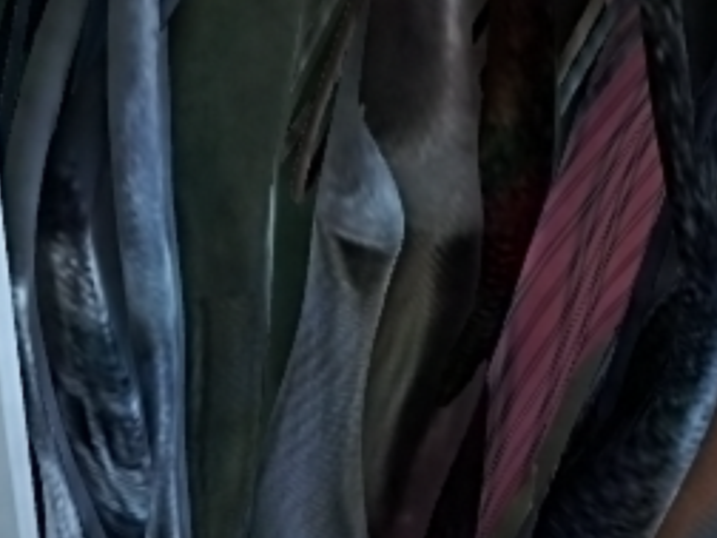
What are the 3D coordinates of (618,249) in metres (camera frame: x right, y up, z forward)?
(0.169, 0.013, 1.677)

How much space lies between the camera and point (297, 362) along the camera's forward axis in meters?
1.212

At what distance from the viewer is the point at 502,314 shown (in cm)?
115.0

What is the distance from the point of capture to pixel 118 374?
1.118 meters

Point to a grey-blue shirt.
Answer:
(320, 533)

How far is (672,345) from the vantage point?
1174 millimetres

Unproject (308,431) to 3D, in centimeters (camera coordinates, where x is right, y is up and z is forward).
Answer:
(-2.4, -7.7, 123.7)

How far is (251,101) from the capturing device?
1081 millimetres

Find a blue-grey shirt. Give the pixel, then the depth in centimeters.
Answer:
[135,24], 106.6 centimeters

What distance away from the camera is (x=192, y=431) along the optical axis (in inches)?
46.48

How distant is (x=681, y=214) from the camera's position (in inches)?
43.10

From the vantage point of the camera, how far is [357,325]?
1.180 m
